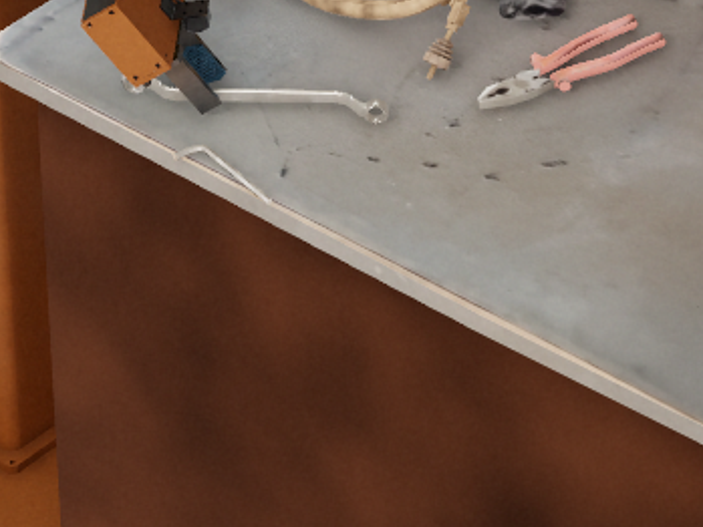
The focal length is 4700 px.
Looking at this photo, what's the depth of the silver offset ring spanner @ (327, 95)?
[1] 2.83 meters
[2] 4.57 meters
2
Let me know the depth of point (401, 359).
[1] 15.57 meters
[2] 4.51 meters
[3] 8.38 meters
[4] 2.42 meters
2
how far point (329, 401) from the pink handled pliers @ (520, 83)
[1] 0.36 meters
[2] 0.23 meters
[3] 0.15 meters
1
